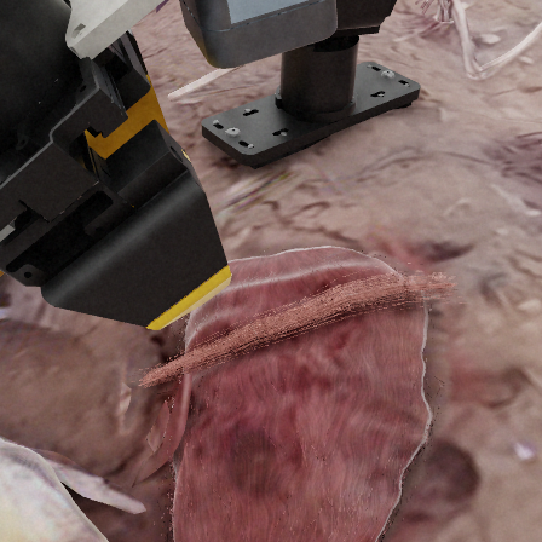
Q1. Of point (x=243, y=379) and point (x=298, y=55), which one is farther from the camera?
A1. Point (x=298, y=55), it's more distant.

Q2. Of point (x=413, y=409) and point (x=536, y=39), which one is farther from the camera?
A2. Point (x=536, y=39), it's more distant.

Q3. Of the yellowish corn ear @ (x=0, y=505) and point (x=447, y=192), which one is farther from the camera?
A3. Point (x=447, y=192), it's more distant.

